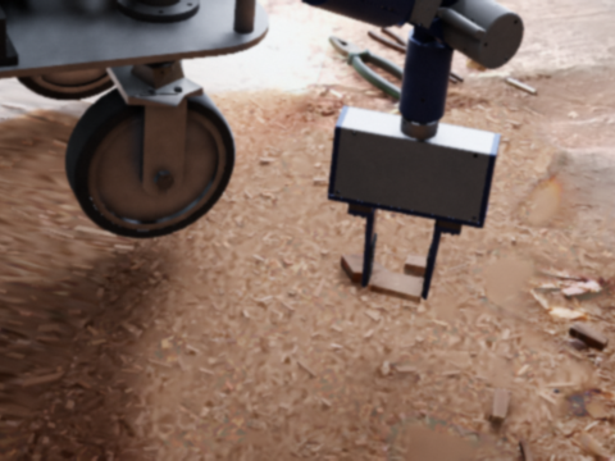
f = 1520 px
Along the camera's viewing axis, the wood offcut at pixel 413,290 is 1.53 m out.
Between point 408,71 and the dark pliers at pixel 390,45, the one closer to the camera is point 408,71.
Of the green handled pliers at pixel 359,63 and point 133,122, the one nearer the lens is point 133,122.
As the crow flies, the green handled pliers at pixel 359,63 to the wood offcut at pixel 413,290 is 0.59 m.
